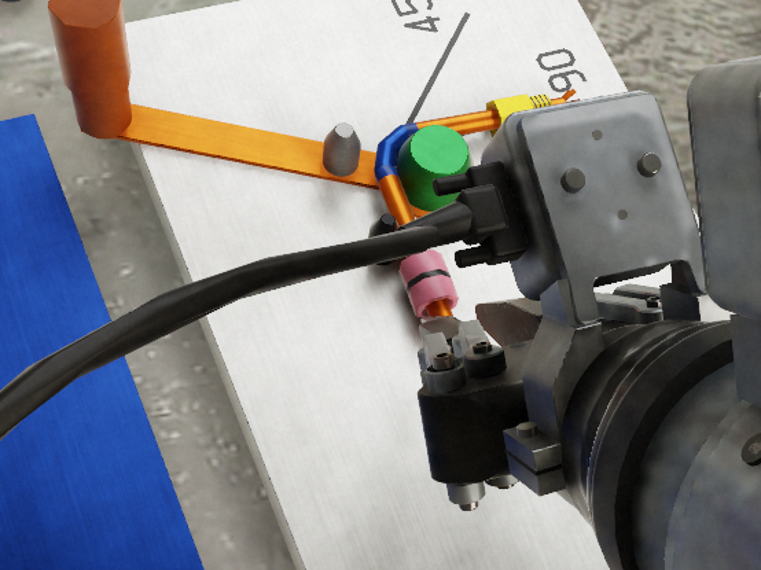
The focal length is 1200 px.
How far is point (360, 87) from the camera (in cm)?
48.6
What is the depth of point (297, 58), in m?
0.485
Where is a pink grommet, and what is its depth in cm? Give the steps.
Pixel: (430, 267)
Edge pixels: (406, 291), (450, 275)
Apparent size = √((450 − 406)² + (291 − 275)²) = 47 px
True size ≈ 1.7 cm
Distance from the camera = focal length × true size ÷ apparent size = 1200 × 1.7 ÷ 47 = 43.4 cm
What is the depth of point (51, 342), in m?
0.413
